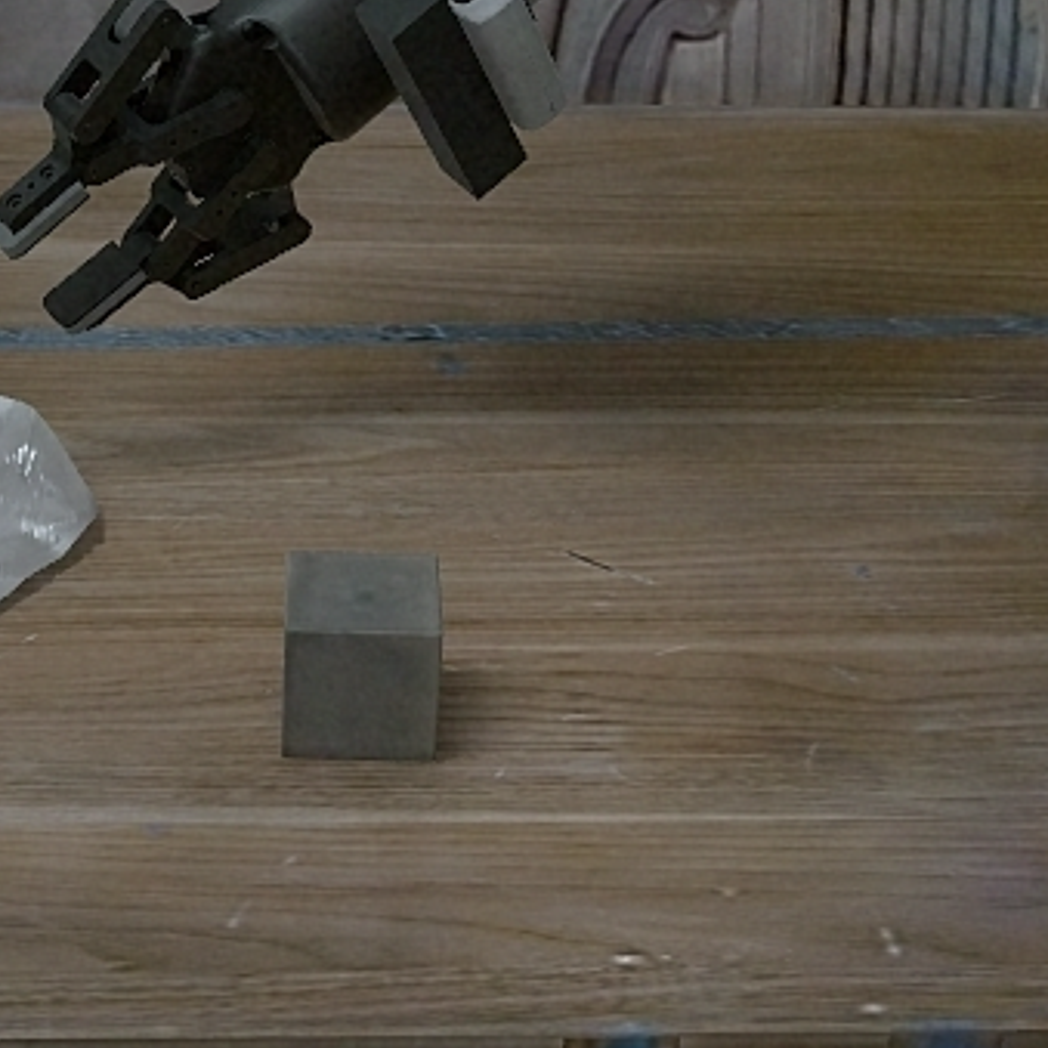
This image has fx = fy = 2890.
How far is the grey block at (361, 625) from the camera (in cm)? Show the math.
Real span ~ 7.4 cm
Opposite edges: (361, 551), (361, 760)
Span in the image = 760 - 551 = 209 px
Depth = focal length * real span / span in the image = 2890 * 7.4 / 209 = 102.3 cm
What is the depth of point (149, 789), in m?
0.984
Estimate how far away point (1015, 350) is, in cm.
127.6
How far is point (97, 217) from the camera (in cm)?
136.5
